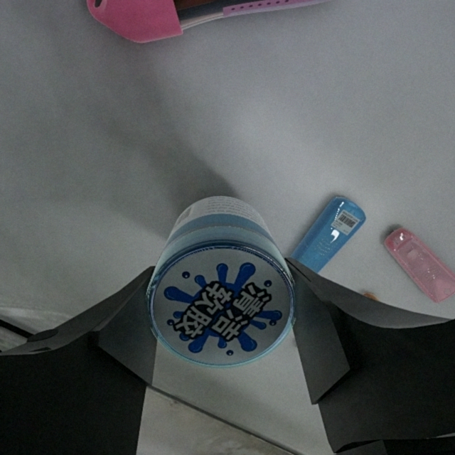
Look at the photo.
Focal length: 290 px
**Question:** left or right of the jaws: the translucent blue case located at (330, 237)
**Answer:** Right.

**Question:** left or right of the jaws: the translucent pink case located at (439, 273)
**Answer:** Right.

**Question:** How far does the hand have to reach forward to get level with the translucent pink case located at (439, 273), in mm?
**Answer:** 36 mm.

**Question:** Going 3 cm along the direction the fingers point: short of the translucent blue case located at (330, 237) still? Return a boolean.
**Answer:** True

